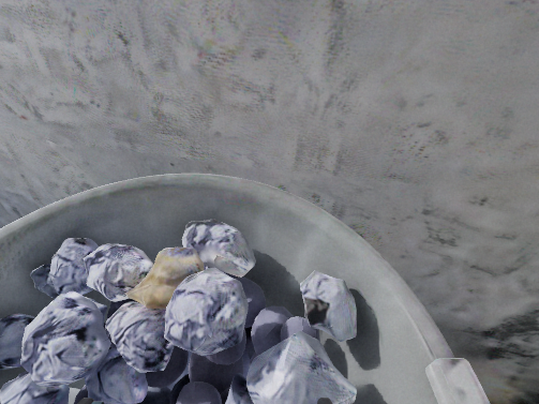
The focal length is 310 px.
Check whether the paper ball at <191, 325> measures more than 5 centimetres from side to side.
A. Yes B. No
B.
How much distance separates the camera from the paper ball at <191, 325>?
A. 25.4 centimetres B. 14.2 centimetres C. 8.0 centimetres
B.
